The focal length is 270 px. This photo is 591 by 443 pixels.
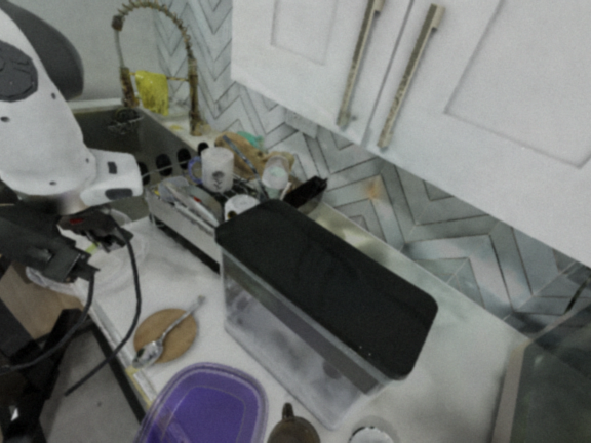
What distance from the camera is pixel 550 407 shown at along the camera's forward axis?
0.36m

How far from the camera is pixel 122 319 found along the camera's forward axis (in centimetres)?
52.6

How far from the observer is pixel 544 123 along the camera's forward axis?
0.25 meters

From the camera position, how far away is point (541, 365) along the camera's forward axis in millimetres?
442

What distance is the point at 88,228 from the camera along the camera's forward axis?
41.8 centimetres

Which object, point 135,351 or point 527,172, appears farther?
point 135,351

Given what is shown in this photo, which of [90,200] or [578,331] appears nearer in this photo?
[90,200]

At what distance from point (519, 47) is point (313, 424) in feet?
1.84

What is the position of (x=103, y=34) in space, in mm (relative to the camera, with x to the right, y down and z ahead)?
(-721, -708, 1091)

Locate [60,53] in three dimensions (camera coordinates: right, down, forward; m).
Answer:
(-0.272, -0.195, 0.339)

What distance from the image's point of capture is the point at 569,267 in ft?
1.73

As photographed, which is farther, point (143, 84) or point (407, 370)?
point (143, 84)

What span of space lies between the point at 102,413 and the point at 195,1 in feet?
5.20

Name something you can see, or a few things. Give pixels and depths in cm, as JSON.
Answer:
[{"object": "black lid", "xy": [354, 298], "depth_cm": 32.4}, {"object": "yellow glove", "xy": [151, 87], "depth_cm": 95.2}, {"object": "clear container", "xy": [289, 350], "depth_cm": 39.1}, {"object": "faucet", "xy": [193, 95], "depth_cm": 101.9}]

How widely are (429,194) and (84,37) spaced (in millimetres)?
1319

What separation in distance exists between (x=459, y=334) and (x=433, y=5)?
642 mm

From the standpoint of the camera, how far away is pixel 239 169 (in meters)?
0.83

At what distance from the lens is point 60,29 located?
3.299ft
